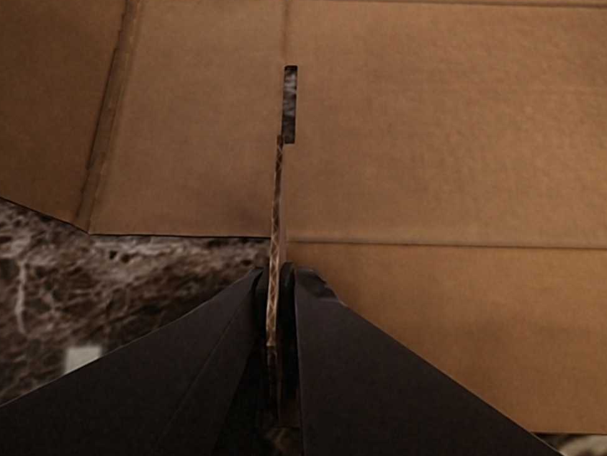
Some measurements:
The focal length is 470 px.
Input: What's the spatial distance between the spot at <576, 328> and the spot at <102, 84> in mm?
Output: 147 millimeters
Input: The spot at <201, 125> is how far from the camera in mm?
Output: 143 millimeters
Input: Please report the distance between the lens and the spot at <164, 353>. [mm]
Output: 50 millimeters
